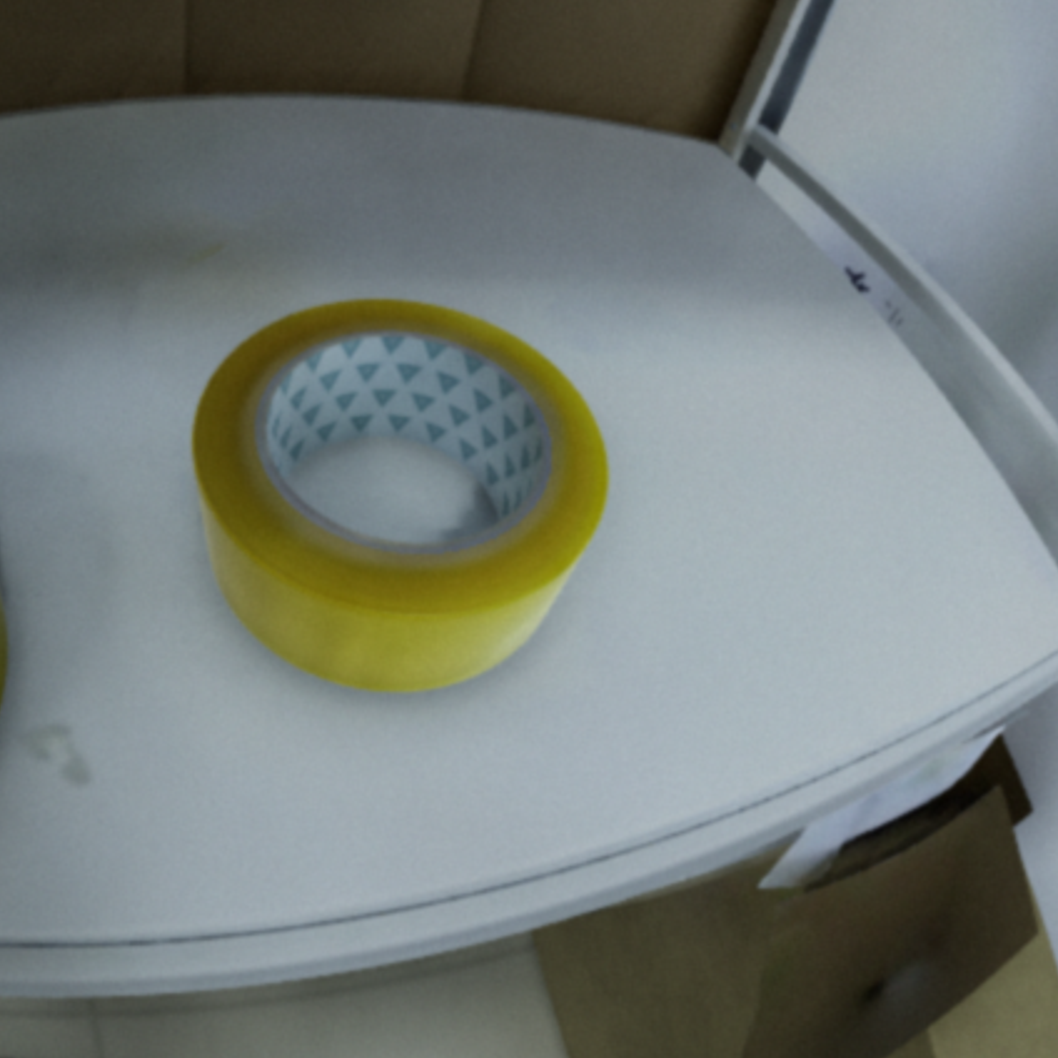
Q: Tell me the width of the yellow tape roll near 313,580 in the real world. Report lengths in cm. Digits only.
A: 10.7
